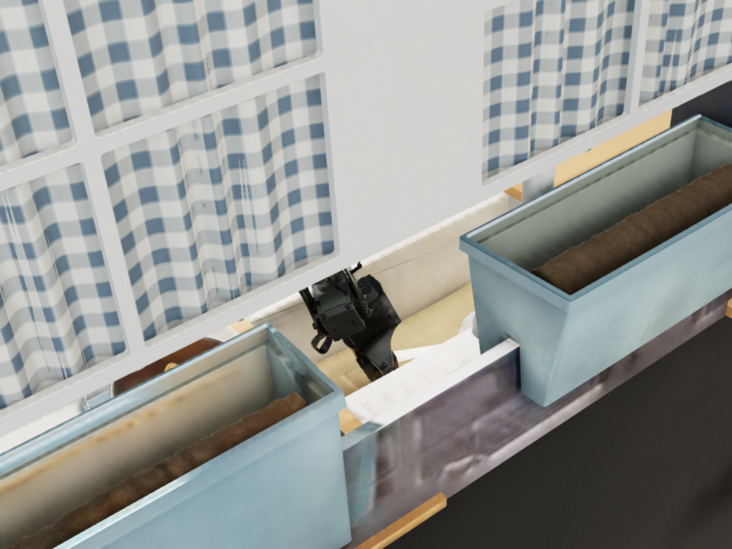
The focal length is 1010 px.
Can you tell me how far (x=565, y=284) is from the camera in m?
0.659

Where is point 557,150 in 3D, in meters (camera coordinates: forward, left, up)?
(0.629, -0.119, 0.077)

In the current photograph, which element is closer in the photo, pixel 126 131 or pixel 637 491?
pixel 126 131

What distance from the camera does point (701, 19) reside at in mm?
691

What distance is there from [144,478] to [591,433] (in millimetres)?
418

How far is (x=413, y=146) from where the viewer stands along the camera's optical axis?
54.7 centimetres

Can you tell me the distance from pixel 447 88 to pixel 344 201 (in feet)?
0.271

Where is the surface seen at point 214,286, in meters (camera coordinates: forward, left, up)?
(0.528, 0.079, -0.006)

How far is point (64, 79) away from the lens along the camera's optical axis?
40.6cm

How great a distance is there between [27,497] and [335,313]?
0.317 metres

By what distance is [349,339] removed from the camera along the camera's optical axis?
0.902m

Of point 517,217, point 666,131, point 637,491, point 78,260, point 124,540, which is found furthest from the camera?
point 637,491

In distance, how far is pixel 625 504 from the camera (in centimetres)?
93.0

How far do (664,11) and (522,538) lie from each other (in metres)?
0.432

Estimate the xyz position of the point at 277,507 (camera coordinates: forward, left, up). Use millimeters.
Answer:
(574, 50, -132)

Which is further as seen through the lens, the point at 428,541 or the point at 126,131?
the point at 428,541

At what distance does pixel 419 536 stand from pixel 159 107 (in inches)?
16.00

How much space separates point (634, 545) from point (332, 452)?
0.518 meters

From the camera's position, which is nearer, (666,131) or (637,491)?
(666,131)

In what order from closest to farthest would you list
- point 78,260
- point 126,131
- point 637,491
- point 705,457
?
point 126,131, point 78,260, point 637,491, point 705,457

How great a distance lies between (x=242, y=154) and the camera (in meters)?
0.495

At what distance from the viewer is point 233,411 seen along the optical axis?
621 mm

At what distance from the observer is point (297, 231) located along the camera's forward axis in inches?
21.56
